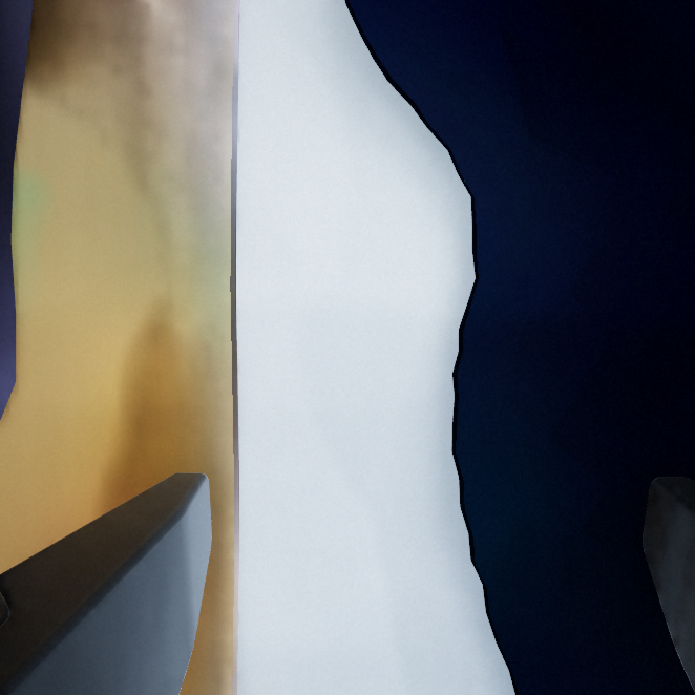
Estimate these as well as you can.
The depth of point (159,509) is 91 mm.
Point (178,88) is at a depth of 123 mm.
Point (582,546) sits 127 mm from the camera.
